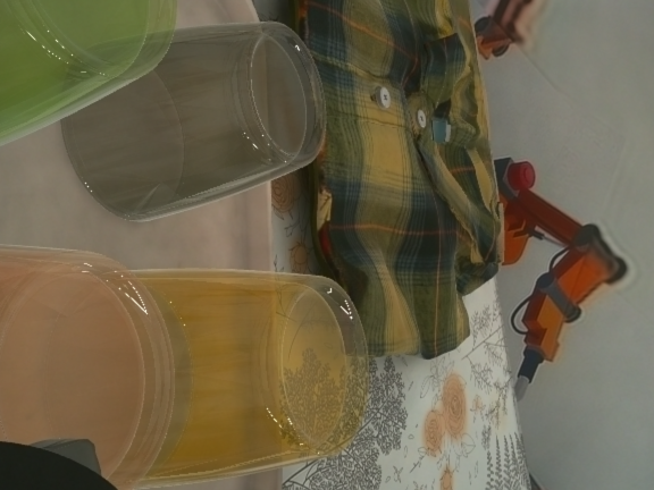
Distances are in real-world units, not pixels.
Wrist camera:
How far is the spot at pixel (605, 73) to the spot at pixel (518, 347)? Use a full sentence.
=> As the crow flies, the spot at pixel (605, 73) to the spot at pixel (518, 347) is 25.1 centimetres.
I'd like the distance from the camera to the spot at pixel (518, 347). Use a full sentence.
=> In this image, the depth of the spot at pixel (518, 347) is roughly 81.6 centimetres.
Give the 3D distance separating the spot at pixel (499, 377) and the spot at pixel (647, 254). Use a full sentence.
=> distance from the spot at pixel (499, 377) to the spot at pixel (647, 254) is roughly 16.4 centimetres
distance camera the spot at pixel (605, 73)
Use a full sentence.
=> The distance from the camera to the spot at pixel (605, 73) is 74.8 centimetres.
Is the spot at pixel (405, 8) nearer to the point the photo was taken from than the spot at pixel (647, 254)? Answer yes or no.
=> Yes
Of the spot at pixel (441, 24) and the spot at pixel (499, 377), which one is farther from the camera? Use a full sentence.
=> Between the spot at pixel (441, 24) and the spot at pixel (499, 377), the one that lies farther from the camera is the spot at pixel (499, 377).
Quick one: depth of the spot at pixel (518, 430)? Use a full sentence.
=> Along the camera's viewing axis, the spot at pixel (518, 430) is 75.0 centimetres out.
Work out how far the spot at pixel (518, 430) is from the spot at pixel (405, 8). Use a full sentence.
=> The spot at pixel (405, 8) lies at a distance from the spot at pixel (518, 430) of about 36.8 centimetres.
